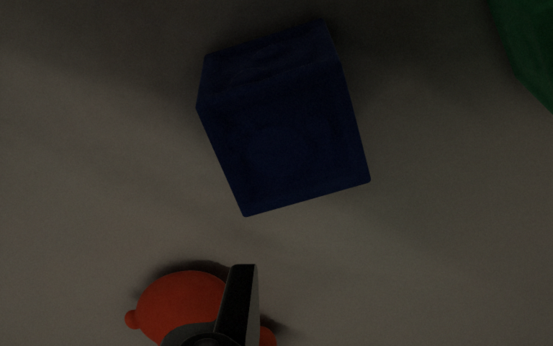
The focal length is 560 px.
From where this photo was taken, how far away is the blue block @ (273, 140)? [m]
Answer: Approx. 0.210 m.
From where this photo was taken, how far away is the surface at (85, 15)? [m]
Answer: Approx. 0.236 m.
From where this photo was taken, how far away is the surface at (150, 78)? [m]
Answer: Approx. 0.252 m.
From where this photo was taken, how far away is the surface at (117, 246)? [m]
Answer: Approx. 0.303 m.
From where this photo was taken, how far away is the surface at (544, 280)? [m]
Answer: Approx. 0.329 m.
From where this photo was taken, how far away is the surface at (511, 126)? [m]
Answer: Approx. 0.273 m.
